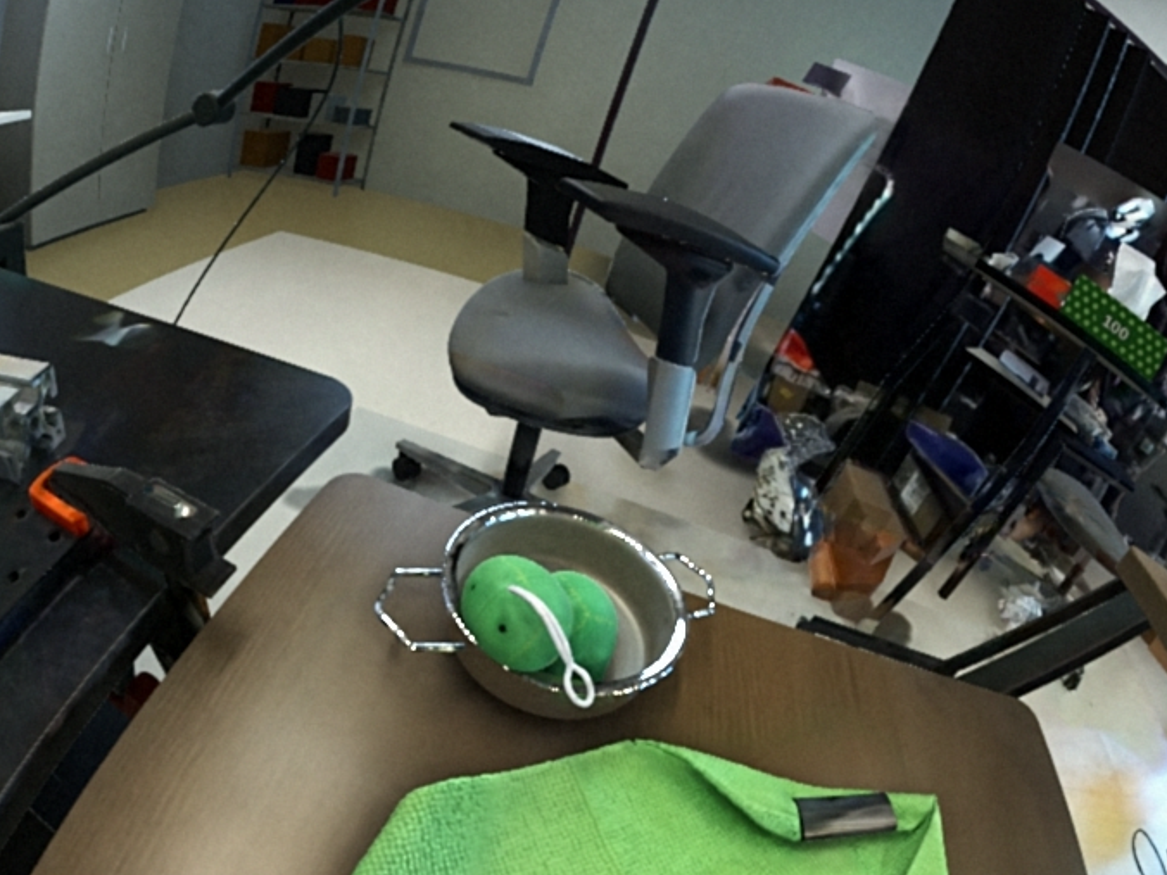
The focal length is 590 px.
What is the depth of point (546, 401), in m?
0.813
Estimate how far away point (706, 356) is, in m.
0.963
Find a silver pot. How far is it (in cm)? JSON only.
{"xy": [660, 615], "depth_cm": 24.4}
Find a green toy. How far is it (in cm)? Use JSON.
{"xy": [525, 613], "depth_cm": 17.9}
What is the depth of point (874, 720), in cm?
25.2
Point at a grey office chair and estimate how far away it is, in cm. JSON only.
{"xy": [513, 327], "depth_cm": 96.2}
